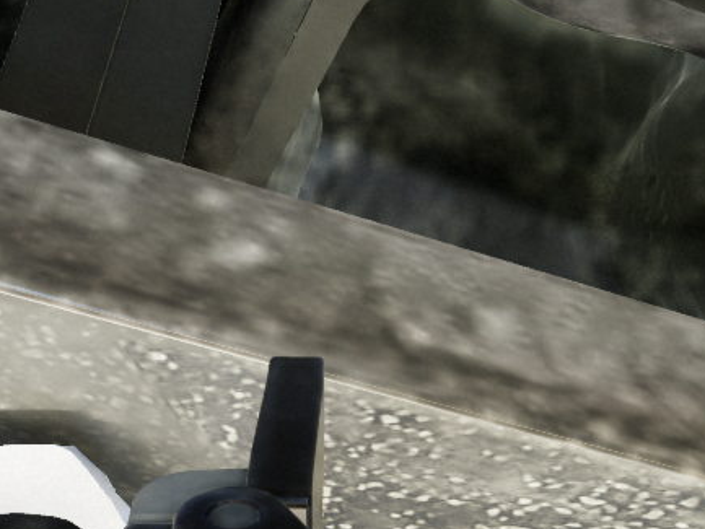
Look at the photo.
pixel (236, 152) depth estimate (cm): 46
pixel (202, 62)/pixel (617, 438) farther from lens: pixel (202, 62)
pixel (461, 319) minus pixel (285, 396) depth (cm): 6
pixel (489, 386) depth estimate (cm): 21
